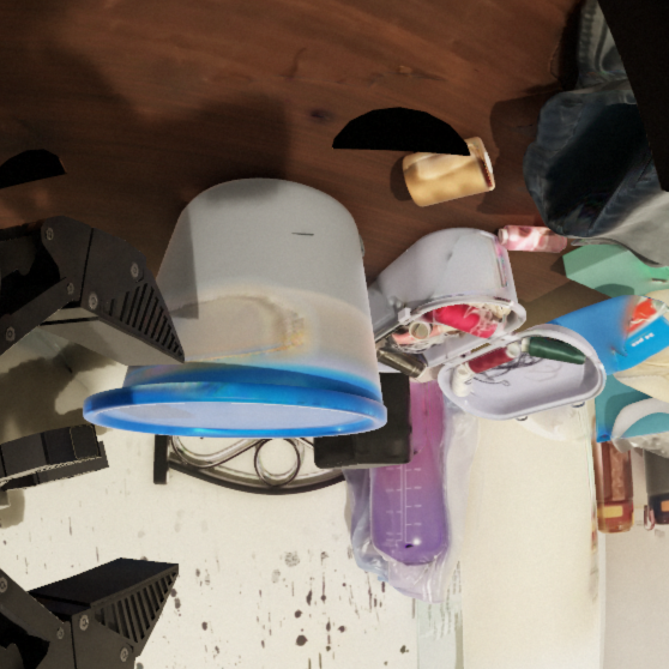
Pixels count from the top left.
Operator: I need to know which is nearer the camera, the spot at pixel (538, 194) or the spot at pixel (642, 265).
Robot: The spot at pixel (538, 194).
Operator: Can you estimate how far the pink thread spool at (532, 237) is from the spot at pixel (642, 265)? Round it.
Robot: 11 cm.
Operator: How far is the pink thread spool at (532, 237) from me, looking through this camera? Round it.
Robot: 36 cm.
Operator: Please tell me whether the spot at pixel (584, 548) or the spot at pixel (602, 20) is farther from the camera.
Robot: The spot at pixel (584, 548).
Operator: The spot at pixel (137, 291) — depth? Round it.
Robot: 16 cm.
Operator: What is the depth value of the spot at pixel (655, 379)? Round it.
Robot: 44 cm.
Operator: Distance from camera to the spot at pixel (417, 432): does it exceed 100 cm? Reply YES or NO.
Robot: NO.
